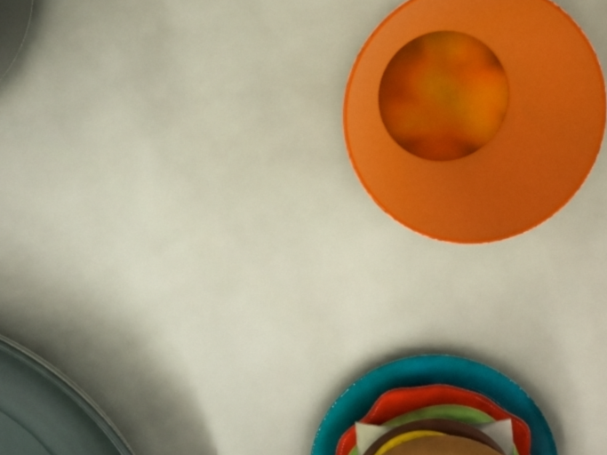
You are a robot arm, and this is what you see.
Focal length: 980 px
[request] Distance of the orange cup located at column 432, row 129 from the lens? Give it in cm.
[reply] About 37.1 cm
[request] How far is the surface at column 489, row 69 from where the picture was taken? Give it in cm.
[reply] About 36.7 cm
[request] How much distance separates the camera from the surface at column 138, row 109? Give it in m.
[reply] About 0.374 m
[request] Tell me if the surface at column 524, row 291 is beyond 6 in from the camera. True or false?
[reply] True
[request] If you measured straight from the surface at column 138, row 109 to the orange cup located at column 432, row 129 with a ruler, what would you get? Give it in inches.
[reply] About 4.4 in
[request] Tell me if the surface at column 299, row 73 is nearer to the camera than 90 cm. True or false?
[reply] True
